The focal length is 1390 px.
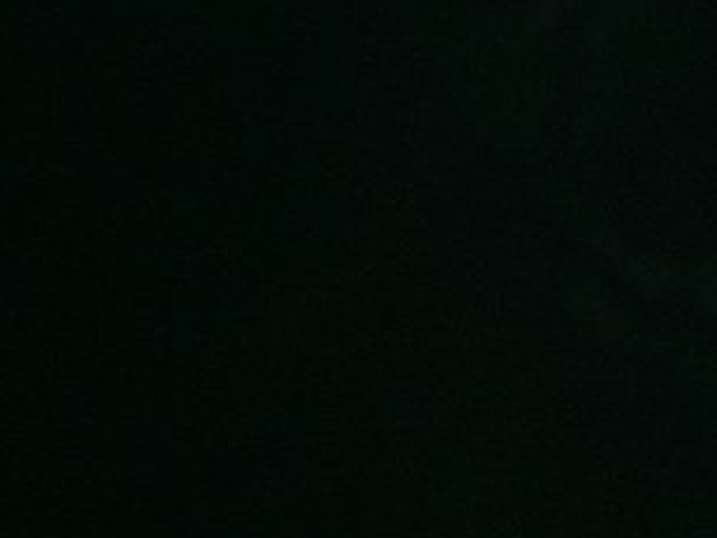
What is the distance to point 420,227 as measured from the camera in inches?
5.42

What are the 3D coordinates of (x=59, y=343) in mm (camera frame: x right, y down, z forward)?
(-30, 7, 138)

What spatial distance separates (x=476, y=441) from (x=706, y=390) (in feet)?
0.076

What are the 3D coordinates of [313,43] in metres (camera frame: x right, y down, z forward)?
(-0.004, -0.022, 0.139)

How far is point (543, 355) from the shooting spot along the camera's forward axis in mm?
137

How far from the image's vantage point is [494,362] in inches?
5.38

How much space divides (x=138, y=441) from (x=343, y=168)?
34mm

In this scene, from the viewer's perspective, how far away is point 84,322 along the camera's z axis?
13.8 cm

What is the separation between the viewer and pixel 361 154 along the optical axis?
0.138 meters

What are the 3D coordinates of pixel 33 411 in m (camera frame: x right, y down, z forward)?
(-0.032, 0.014, 0.137)

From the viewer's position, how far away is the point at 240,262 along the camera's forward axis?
0.138 metres

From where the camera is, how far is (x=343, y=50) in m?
0.139

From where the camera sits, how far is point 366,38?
139 millimetres

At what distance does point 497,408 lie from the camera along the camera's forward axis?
0.448ft
